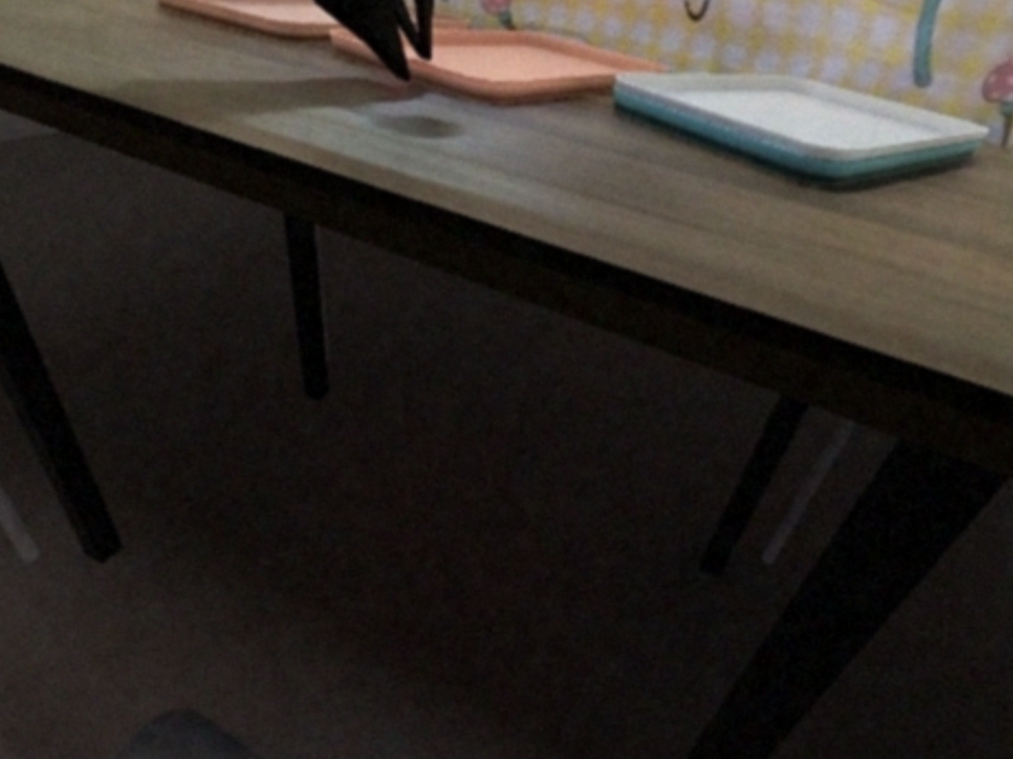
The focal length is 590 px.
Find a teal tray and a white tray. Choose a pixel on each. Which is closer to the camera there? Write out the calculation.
Teal tray: pixel (657, 115), depth: about 45.8 cm
White tray: pixel (800, 104), depth: about 59.5 cm
Compare the depths: 45.8 < 59.5
Closer: teal tray
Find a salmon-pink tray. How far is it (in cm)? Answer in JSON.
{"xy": [280, 14], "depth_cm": 67.4}
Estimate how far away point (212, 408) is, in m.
1.192
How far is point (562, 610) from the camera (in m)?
0.930
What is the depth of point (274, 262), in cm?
171.1
